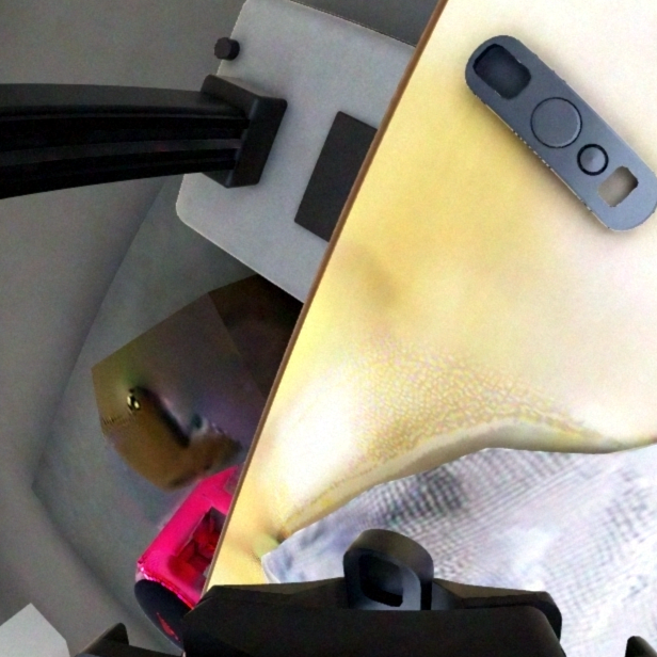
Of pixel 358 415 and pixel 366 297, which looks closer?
pixel 366 297

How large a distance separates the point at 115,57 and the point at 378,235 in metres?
1.38

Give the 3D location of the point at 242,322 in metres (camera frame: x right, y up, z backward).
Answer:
(-0.158, 0.010, -0.943)

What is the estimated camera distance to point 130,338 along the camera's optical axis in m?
1.50

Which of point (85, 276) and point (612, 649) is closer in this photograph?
point (612, 649)

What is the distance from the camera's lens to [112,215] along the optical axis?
138.8cm

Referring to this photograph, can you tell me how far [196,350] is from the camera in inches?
37.88

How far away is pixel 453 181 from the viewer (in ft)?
0.65

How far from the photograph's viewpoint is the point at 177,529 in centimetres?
122.9

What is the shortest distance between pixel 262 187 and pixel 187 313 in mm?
273

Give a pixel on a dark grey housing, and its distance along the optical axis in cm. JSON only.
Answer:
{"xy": [491, 77], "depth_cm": 17.4}

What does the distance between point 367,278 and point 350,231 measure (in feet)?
0.07

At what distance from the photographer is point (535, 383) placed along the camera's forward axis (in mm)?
208

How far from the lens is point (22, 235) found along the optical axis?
5.556 feet

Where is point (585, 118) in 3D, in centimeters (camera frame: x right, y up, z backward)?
(9.0, 7.5, -15.7)

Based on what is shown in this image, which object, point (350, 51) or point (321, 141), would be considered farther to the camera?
point (321, 141)

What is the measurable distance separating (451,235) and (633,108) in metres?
0.09

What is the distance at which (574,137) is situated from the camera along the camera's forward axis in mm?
161
